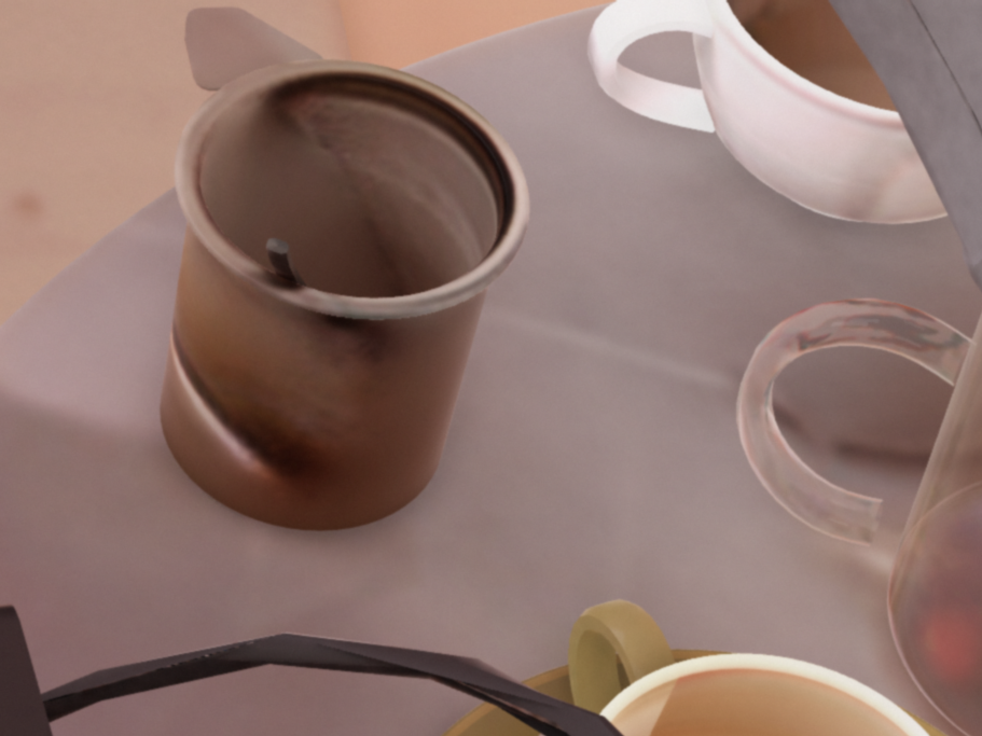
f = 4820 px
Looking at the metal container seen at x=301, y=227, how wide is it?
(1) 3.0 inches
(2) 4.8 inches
1
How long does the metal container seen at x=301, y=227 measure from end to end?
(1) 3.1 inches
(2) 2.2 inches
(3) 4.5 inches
3
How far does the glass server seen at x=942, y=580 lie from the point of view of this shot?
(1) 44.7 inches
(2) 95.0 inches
1
